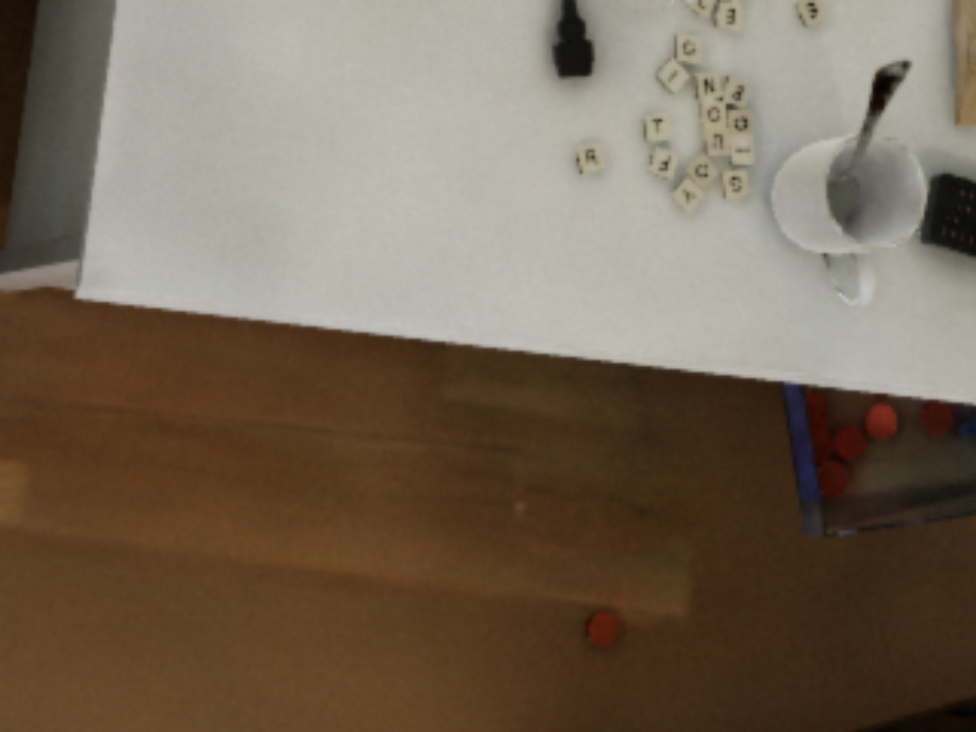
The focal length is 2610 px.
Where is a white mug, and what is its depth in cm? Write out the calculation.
Position in the image: (803, 211)
Endpoints: (807, 249), (912, 156)
Size in the image = √((912 − 807)² + (249 − 156)²) = 140 px
Actual size ≈ 10.0 cm
Depth = focal length × actual size ÷ size in the image = 2610 × 10.0 ÷ 140 = 186.4 cm
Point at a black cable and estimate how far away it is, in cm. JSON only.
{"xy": [574, 56], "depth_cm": 181.8}
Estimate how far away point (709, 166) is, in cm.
186.7
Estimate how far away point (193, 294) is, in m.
1.71
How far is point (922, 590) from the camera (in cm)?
260.1
